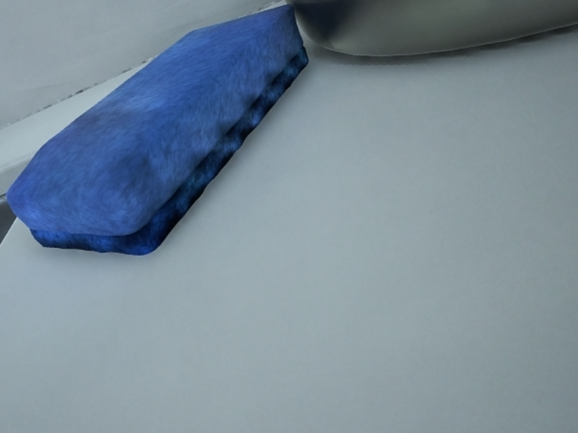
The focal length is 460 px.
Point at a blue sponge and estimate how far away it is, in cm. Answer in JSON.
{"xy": [230, 73], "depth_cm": 13.2}
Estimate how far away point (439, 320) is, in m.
0.065
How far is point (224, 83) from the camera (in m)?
0.130
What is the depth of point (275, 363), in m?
0.070
